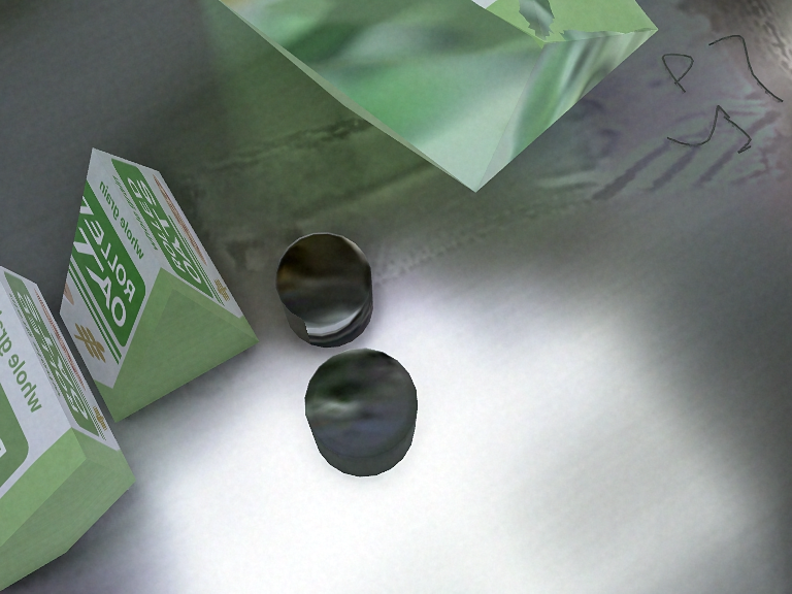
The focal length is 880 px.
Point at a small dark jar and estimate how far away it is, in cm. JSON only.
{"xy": [358, 415], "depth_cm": 33.5}
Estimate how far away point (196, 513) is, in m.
0.36
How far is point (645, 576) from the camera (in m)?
0.36
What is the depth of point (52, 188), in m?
0.42
